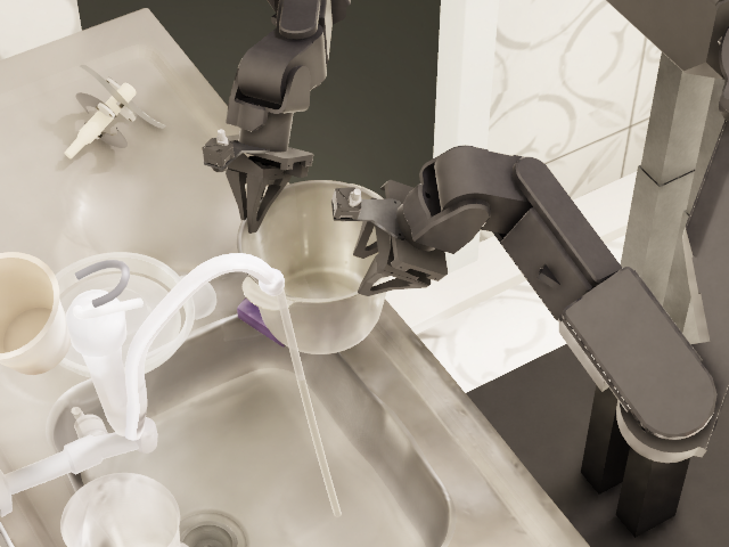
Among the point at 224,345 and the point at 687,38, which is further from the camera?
the point at 224,345

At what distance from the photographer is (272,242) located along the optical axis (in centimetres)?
194.9

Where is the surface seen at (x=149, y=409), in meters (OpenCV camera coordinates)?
(-0.263, 0.167, 2.022)

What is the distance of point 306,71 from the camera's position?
184.1cm

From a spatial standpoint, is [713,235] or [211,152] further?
[211,152]

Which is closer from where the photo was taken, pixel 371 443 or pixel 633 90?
pixel 371 443

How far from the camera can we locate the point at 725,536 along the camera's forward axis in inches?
101.64

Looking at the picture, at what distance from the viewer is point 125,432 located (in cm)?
167.3

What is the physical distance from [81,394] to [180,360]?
13.0 centimetres

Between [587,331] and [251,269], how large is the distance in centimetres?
32.4

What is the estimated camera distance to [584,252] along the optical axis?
1607 mm

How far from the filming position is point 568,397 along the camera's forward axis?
9.060ft

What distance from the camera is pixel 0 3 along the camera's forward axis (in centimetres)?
226.7

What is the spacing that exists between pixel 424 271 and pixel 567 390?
1.149m

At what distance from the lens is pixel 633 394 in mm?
1547

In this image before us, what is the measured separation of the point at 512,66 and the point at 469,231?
136.7cm

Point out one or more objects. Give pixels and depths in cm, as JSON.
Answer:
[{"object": "sink basin", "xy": [411, 483], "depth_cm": 191.5}, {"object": "chopper blade", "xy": [107, 113], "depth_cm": 217.8}, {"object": "white tap", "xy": [125, 402], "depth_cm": 164.7}]

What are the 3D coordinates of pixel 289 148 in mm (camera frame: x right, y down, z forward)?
(-85, -143, 1885)
